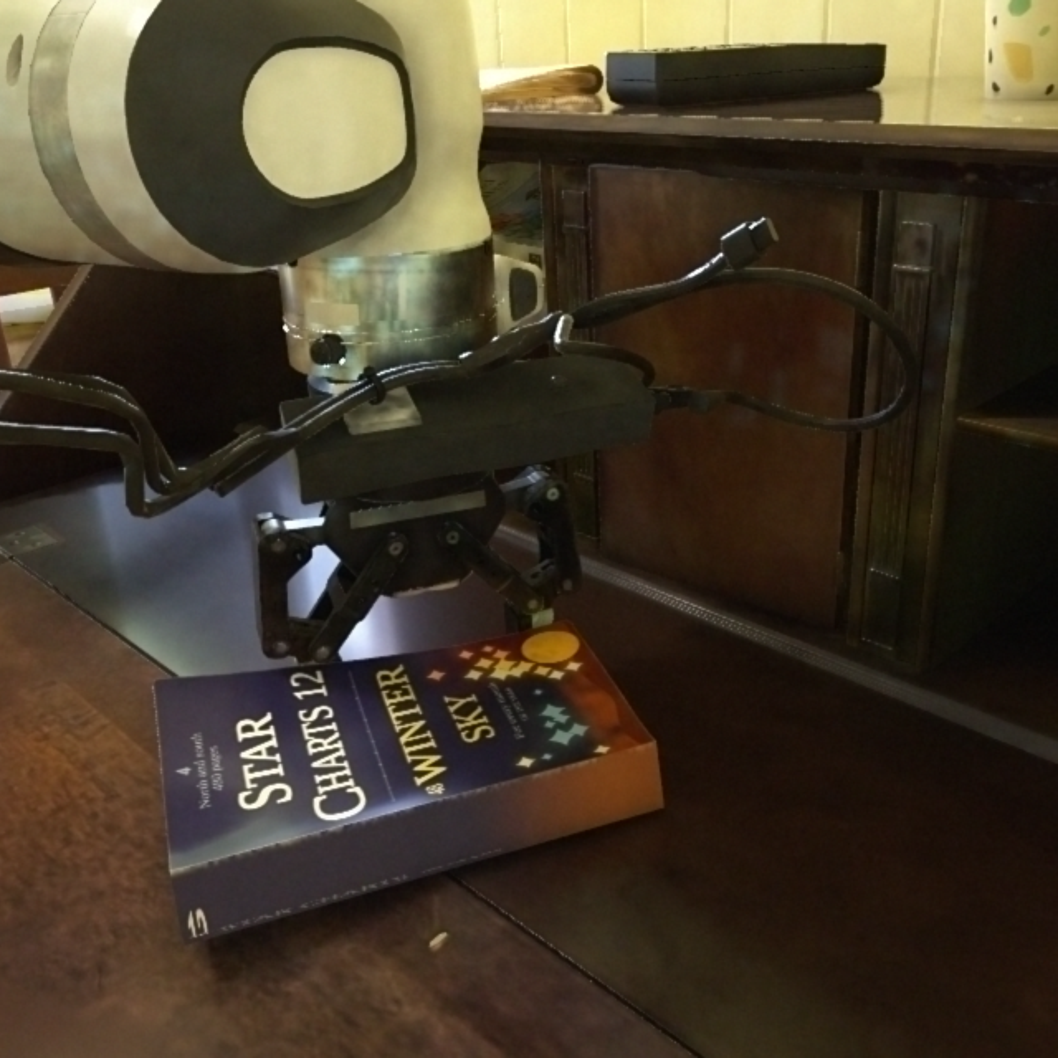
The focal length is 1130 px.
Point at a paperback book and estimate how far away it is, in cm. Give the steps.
Location: (551, 721)
Edge pixels: (165, 812), (656, 741)
Size in the image = √((656 − 165)² + (812 − 741)²) = 496 px
True size ≈ 19.2 cm
Distance from the camera = focal length × true size ÷ size in the image = 1130 × 19.2 ÷ 496 = 43.7 cm
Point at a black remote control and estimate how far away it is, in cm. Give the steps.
Location: (797, 63)
Edge pixels: (605, 81), (884, 65)
Size in the image = √((884 − 605)² + (81 − 65)²) = 279 px
True size ≈ 16.0 cm
Distance from the camera = focal length × true size ÷ size in the image = 1130 × 16.0 ÷ 279 = 64.8 cm
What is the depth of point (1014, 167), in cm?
43.0
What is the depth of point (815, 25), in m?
0.782
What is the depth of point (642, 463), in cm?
62.7
